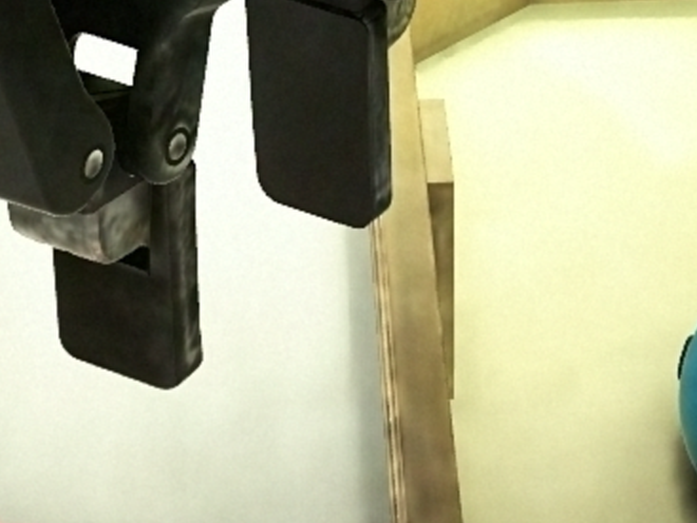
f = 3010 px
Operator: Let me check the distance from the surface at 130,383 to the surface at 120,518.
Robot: 1.7 in
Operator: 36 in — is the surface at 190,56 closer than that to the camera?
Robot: yes
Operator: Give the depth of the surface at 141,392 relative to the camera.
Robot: 23.5 in
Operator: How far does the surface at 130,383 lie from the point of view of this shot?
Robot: 23.6 in
